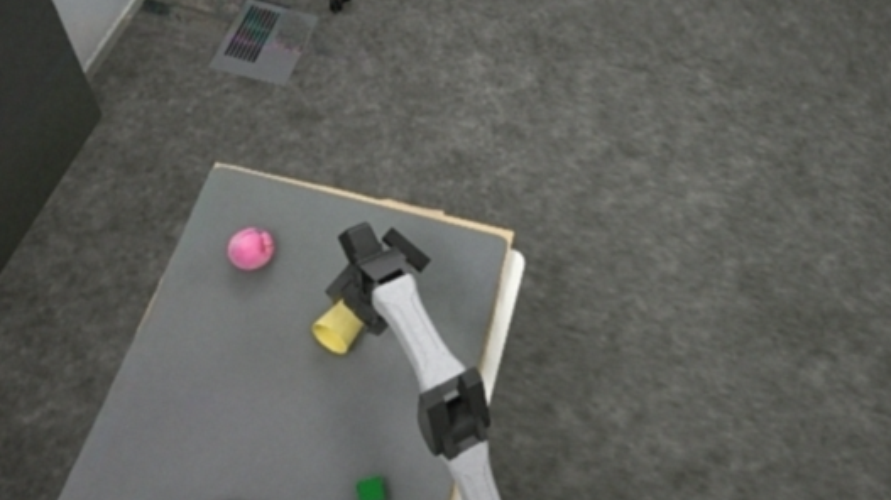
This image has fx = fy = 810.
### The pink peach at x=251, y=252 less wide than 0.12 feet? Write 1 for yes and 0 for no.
0

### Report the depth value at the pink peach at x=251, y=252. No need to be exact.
The pink peach at x=251, y=252 appears at a camera distance of 5 feet.

